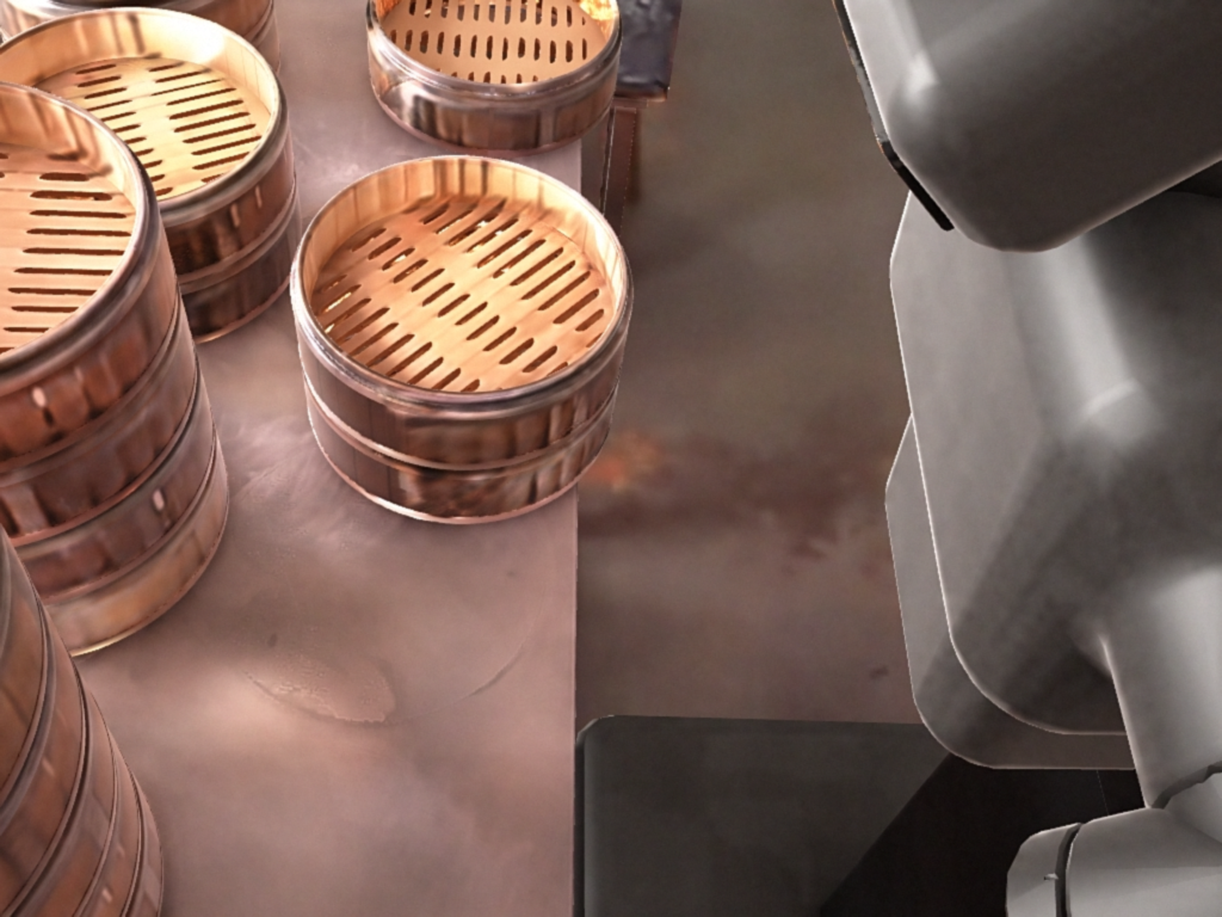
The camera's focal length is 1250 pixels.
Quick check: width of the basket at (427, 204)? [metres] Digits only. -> 0.202
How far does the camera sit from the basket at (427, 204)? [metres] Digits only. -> 0.855
